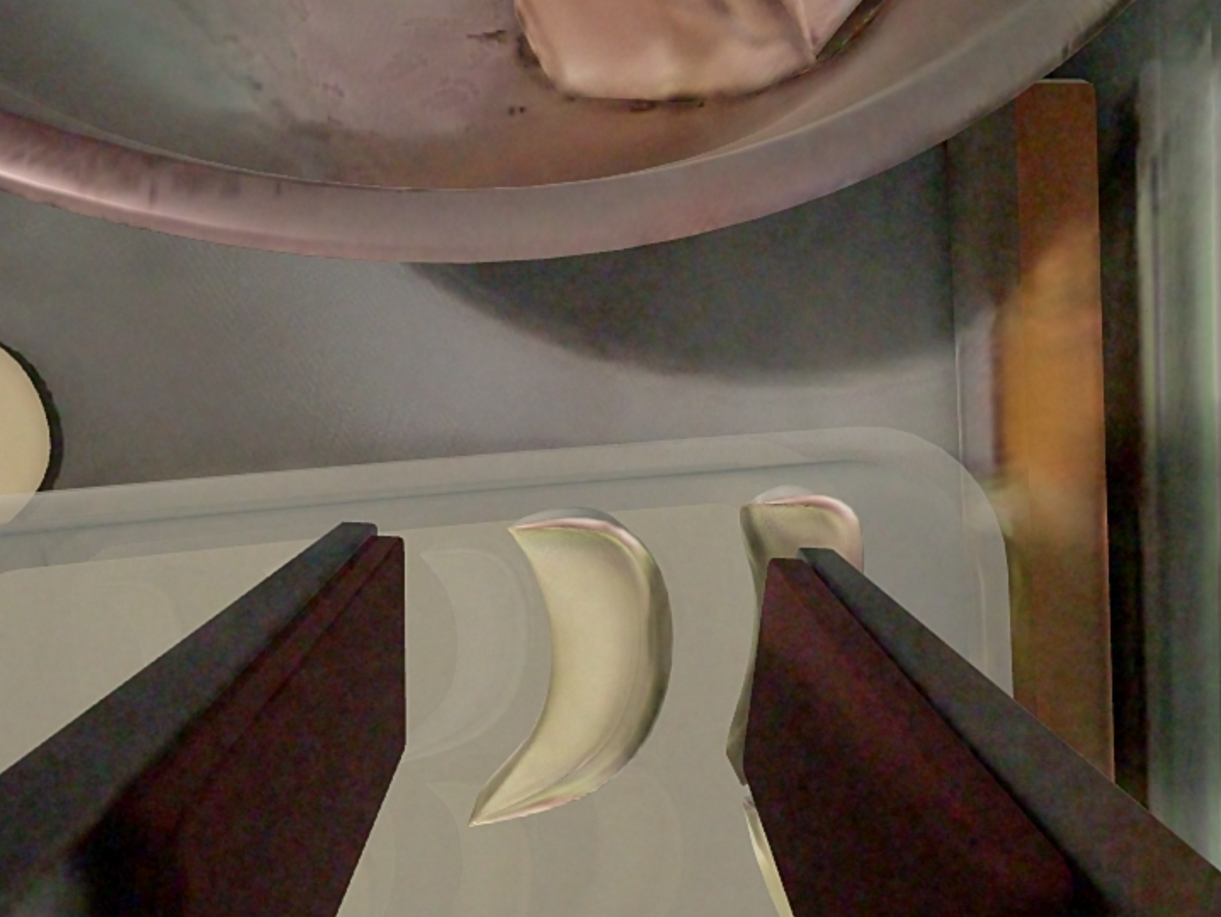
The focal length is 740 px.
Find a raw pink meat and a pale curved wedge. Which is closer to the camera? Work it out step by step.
Raw pink meat: pixel (686, 26), depth: about 17.3 cm
Pale curved wedge: pixel (580, 563), depth: about 13.8 cm
Comparison: 13.8 < 17.3
Closer: pale curved wedge
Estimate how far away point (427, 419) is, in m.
0.198
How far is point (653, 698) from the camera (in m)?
0.128
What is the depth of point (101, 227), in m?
0.183
